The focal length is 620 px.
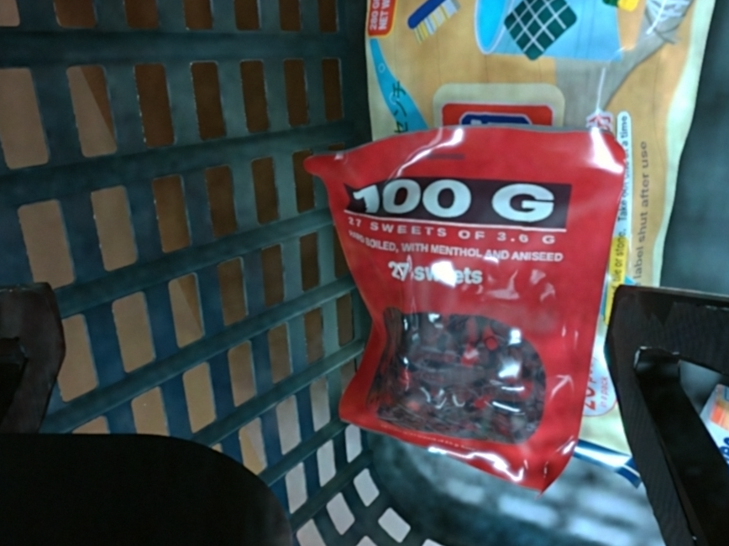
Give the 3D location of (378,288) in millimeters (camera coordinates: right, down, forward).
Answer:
(5, 6, 248)

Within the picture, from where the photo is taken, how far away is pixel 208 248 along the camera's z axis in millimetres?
226

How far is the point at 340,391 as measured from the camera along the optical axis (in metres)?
0.310

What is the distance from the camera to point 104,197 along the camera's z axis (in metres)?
0.415

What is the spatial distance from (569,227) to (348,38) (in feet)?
0.442

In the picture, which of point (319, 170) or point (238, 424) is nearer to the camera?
point (319, 170)

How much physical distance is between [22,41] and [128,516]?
7.00 inches

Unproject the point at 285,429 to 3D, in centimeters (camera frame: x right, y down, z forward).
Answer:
(-5.6, 11.0, 43.1)

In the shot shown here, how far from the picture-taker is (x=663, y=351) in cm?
8.7

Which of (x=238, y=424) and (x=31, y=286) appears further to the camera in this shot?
(x=238, y=424)

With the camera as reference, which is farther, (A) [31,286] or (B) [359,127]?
(B) [359,127]

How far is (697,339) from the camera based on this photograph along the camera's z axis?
78 mm

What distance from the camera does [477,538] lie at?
323 millimetres

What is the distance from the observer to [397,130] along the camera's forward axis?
0.246 metres

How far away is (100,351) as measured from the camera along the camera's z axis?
19.7 cm

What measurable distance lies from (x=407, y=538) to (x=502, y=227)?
0.641 ft

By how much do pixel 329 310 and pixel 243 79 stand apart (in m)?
0.154

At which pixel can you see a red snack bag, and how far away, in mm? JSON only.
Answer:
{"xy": [501, 240], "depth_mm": 210}
